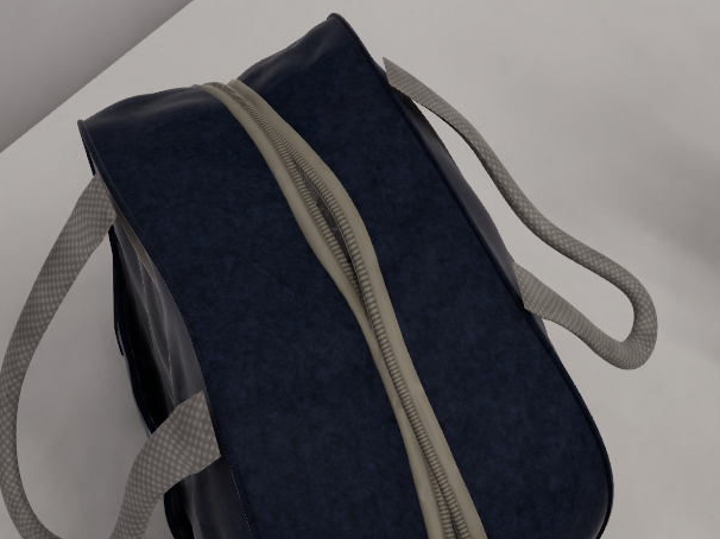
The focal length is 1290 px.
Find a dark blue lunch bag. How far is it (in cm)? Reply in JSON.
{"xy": [359, 413], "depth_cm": 36.7}
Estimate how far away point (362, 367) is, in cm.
37.5
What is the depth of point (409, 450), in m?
0.368
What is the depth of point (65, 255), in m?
0.415
